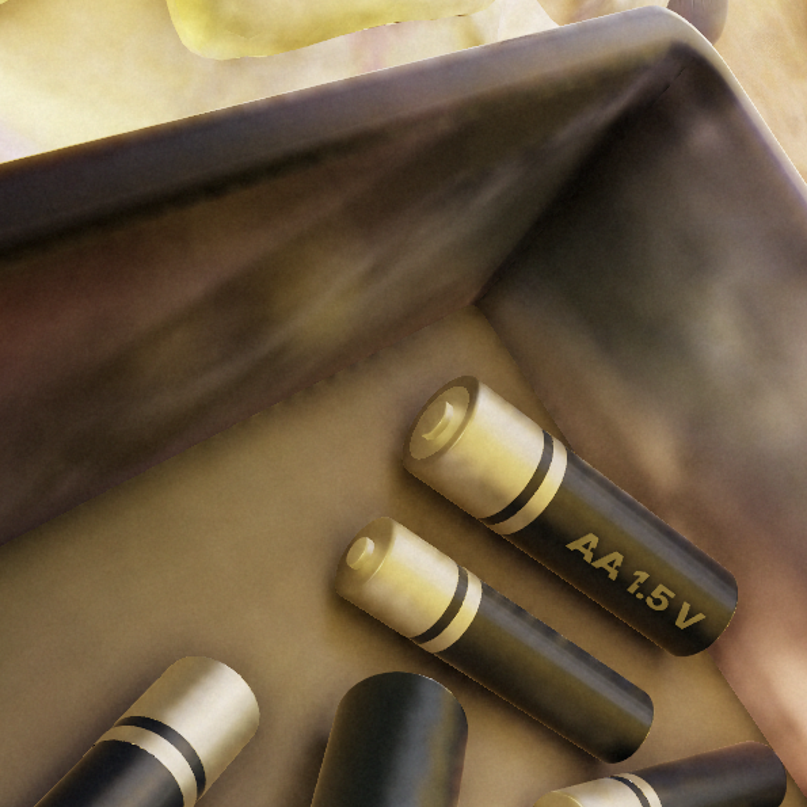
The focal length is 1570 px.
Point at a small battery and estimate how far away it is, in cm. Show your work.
Pixel: (400, 571)
Opposite edges: (472, 679), (520, 606)
Apparent size = √((520 - 472)² + (679 - 606)²) = 87 px
Real size ≈ 1.0 cm
Depth = focal length · real size / apparent size = 1570 · 1.0 / 87 = 18.0 cm
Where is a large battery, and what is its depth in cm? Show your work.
Pixel: (487, 453)
Opposite edges: (540, 562), (605, 476)
Apparent size = √((605 - 540)² + (562 - 476)²) = 108 px
Real size ≈ 1.4 cm
Depth = focal length · real size / apparent size = 1570 · 1.4 / 108 = 20.4 cm
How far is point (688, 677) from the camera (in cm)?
22.0
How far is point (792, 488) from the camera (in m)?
0.22
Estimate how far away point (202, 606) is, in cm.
16.1
